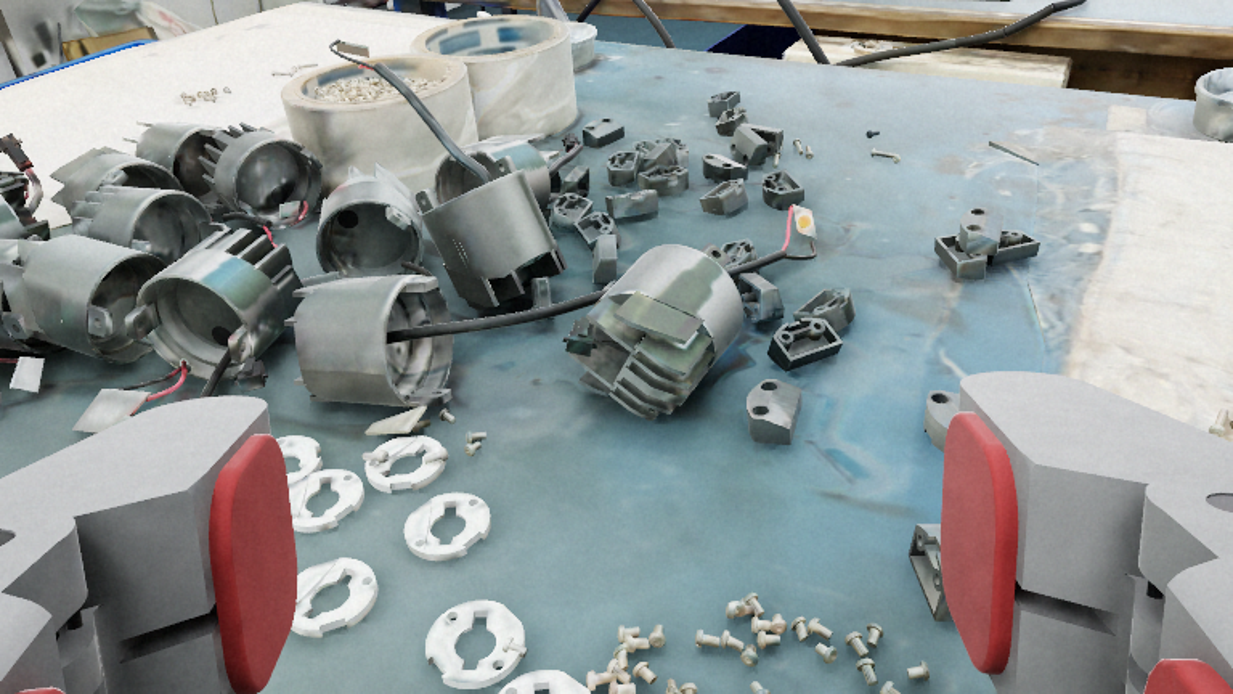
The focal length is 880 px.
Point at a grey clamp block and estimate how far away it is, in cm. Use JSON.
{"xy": [726, 196], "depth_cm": 42.1}
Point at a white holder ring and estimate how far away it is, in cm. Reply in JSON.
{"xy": [467, 538], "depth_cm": 25.4}
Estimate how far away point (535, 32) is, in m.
0.558
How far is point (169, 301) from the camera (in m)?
0.333
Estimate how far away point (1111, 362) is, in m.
0.305
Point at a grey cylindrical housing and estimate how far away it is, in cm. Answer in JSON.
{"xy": [500, 251], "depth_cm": 33.9}
